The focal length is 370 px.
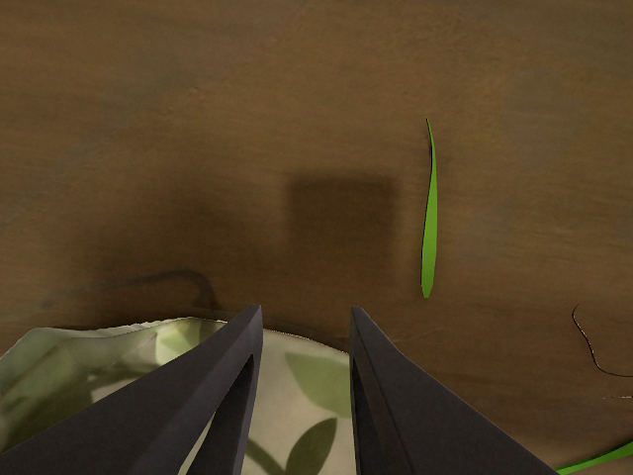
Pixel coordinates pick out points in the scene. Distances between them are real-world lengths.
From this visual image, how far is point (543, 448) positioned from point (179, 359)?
248mm

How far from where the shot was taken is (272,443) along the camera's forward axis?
0.177 metres

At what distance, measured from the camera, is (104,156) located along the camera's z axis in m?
0.149

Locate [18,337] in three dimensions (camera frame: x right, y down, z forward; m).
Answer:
(-0.156, 0.052, 0.195)

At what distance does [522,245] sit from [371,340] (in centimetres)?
11.3

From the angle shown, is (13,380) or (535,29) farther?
(13,380)

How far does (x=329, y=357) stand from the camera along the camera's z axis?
0.583ft

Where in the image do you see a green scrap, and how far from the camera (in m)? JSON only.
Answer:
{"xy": [427, 242], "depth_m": 0.160}

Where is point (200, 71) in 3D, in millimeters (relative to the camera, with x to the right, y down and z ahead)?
(-42, -59, 133)

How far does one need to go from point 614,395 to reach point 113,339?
0.854 ft

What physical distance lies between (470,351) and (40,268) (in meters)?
0.213

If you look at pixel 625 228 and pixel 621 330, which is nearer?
pixel 625 228

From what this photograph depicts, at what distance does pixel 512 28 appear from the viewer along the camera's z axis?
0.410ft

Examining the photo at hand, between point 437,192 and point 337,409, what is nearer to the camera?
point 437,192

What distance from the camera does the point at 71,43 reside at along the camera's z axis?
0.427 ft

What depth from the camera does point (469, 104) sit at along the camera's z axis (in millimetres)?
136

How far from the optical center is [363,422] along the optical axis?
3.63 inches

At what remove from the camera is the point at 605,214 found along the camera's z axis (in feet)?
0.508

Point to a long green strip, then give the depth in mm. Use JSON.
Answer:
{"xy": [622, 448], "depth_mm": 220}
